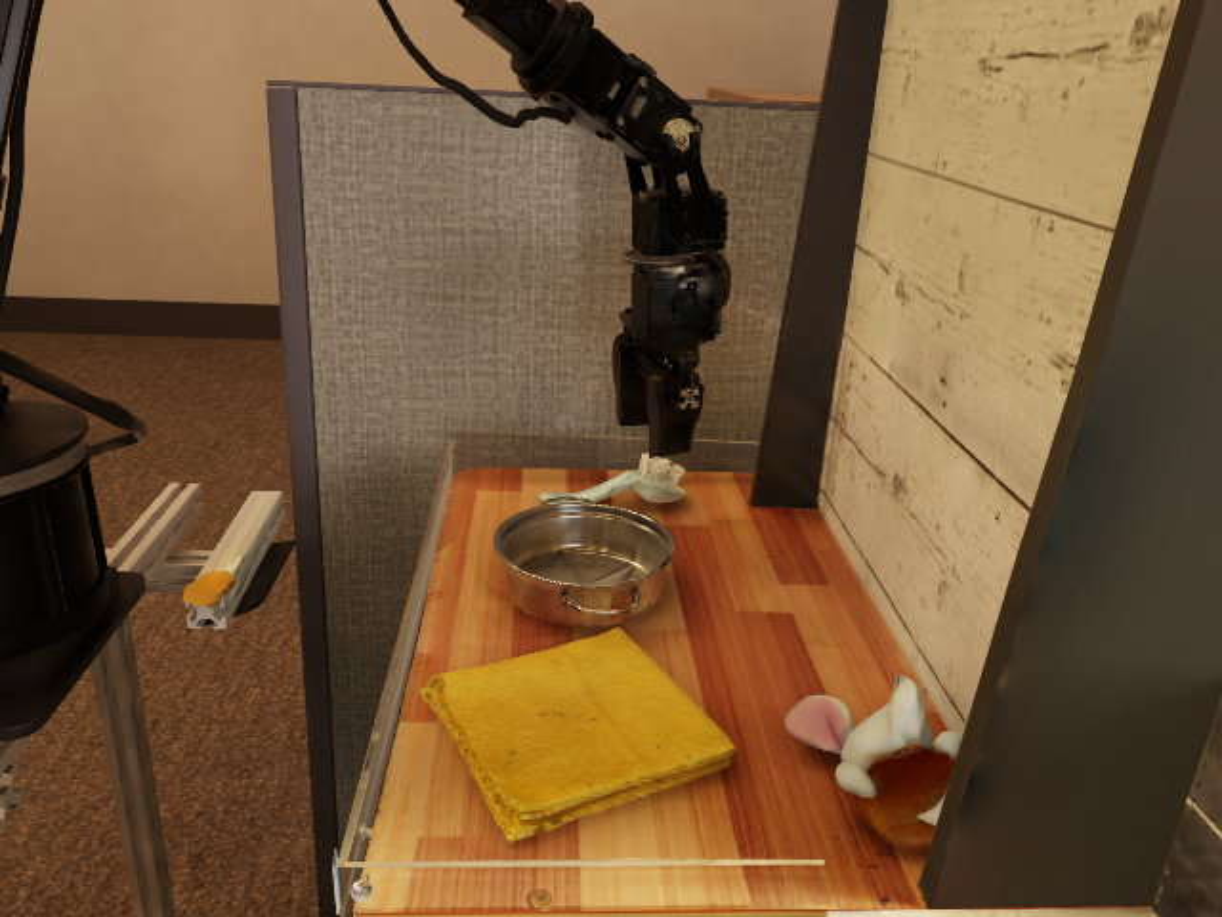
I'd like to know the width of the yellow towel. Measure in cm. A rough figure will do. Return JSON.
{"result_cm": 10}
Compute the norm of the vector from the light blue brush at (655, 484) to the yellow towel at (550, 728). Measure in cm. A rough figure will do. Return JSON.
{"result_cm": 25}
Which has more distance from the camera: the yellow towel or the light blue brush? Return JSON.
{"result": "light blue brush"}
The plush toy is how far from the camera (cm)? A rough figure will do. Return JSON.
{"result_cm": 38}
